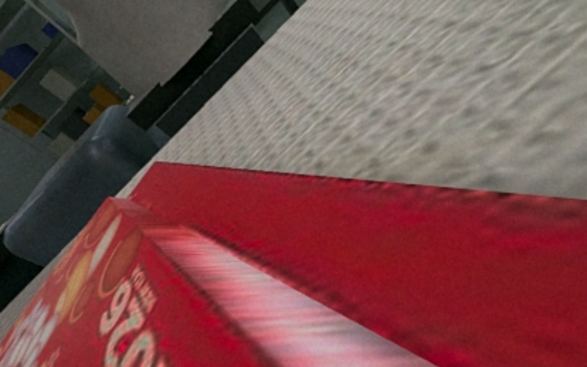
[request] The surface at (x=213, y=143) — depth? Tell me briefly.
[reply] Around 15.6 centimetres.
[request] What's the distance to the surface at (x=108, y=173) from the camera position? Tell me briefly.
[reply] Roughly 32.9 centimetres from the viewpoint.
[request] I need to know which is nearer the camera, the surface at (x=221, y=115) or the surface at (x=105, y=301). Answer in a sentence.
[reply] I'd say the surface at (x=105, y=301).
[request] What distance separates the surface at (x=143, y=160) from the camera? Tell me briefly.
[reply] Around 36.1 centimetres.
